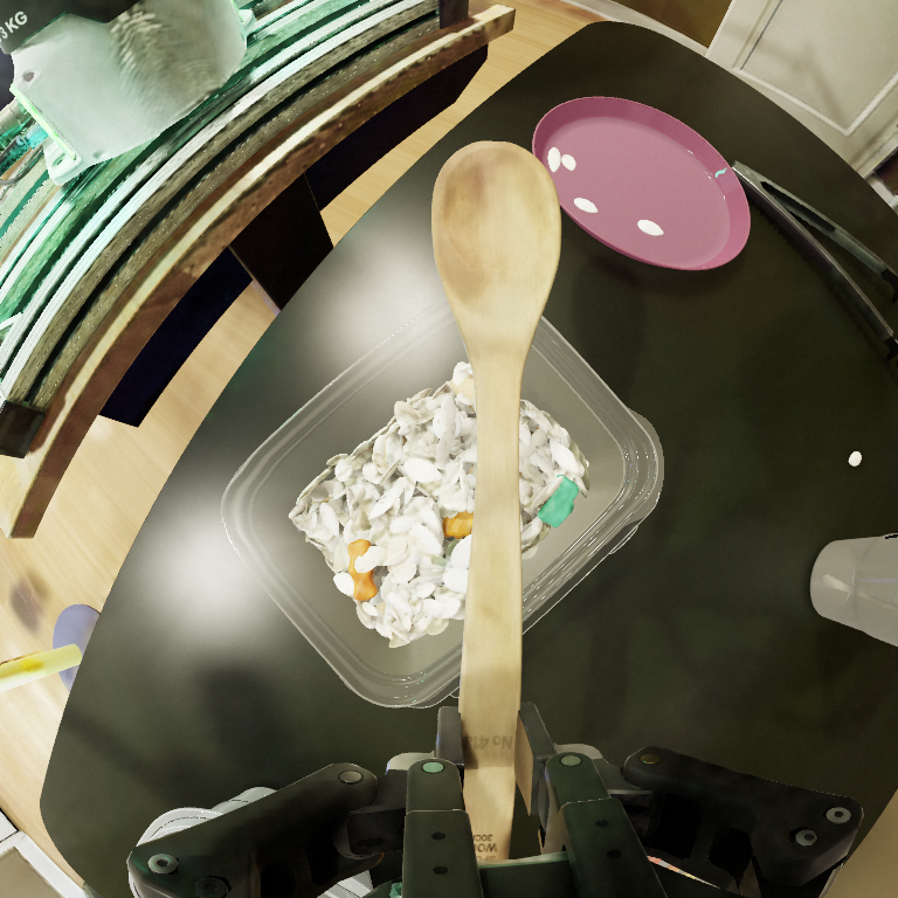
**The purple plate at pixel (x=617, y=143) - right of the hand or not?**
yes

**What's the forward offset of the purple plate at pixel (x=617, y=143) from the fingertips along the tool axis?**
about 11.9 cm

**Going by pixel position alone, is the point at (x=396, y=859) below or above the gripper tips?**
below

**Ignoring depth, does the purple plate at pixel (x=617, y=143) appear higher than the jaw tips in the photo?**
yes

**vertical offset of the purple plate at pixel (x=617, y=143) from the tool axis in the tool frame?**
up: 37.0 cm

